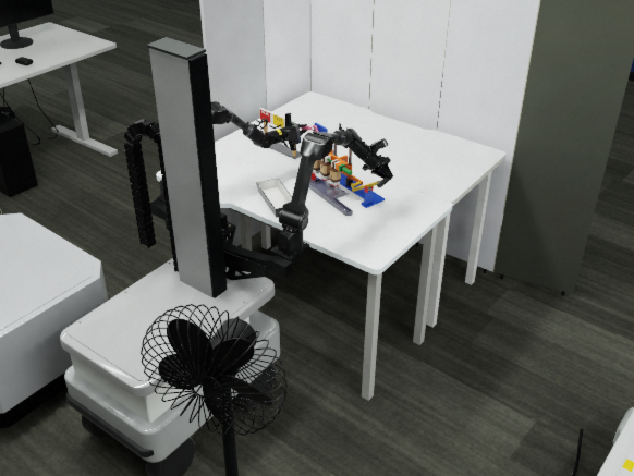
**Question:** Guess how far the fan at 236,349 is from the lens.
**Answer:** 1.84 m

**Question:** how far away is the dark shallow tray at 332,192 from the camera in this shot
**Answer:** 3.16 m

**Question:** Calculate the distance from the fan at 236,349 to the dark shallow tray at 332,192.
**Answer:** 1.43 m

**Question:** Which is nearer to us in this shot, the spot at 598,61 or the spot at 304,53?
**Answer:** the spot at 598,61

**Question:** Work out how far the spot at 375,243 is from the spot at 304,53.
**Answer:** 1.56 m

